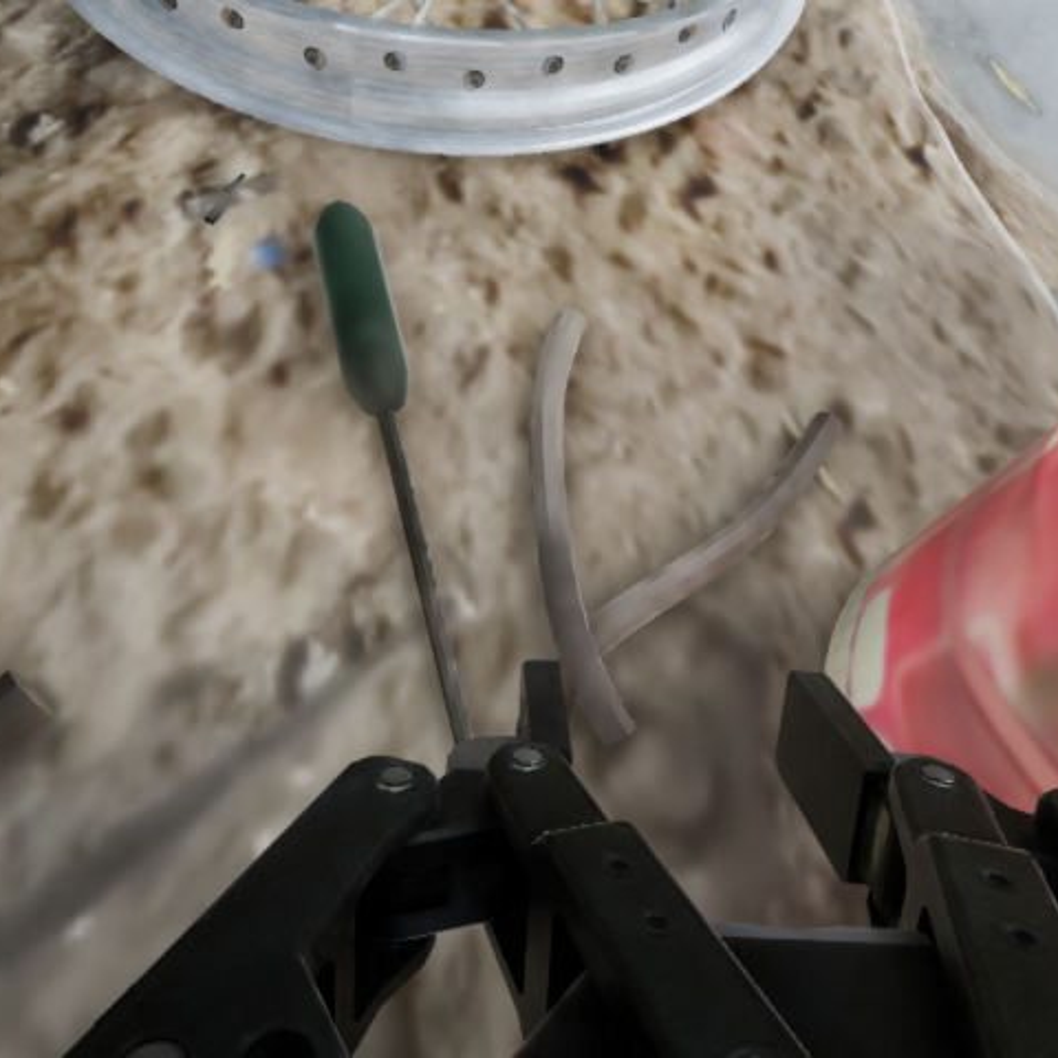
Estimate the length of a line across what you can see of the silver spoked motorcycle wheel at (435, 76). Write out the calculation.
Real size ≈ 5.3 cm
Edge pixels: (435, 24), (435, 153)
Size in the image = 153 − 24 = 129 px
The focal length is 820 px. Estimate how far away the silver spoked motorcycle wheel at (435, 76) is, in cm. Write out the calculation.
Depth = focal length × real size / size in the image = 820 × 5.3 / 129 = 33.7 cm
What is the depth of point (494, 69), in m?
0.35
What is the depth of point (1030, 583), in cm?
18.4
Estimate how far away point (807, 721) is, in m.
0.15
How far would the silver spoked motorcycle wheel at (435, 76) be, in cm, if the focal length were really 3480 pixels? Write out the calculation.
Depth = focal length × real size / size in the image = 3480 × 5.3 / 129 = 143.0 cm
